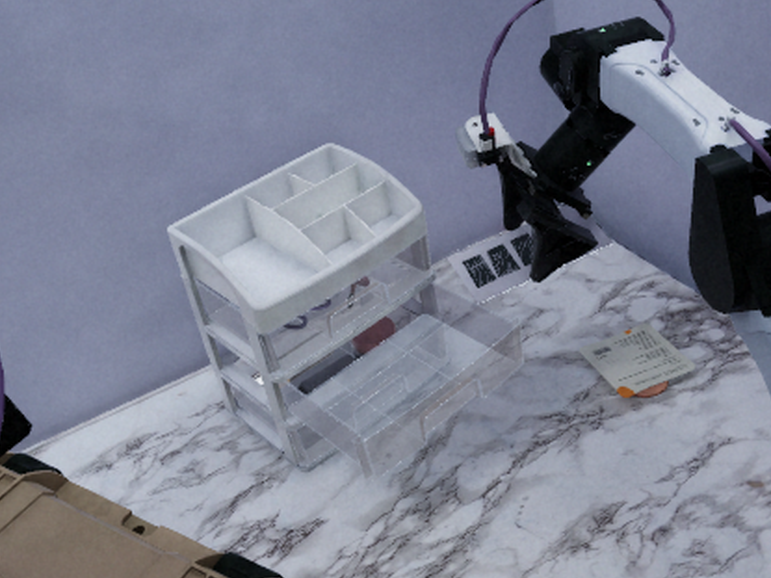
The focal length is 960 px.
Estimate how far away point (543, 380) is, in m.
1.141
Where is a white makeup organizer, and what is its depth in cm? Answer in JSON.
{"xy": [361, 311], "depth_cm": 106.7}
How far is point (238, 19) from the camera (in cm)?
111.7
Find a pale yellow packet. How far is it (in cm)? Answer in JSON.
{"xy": [628, 357], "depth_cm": 114.3}
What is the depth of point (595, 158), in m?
0.952
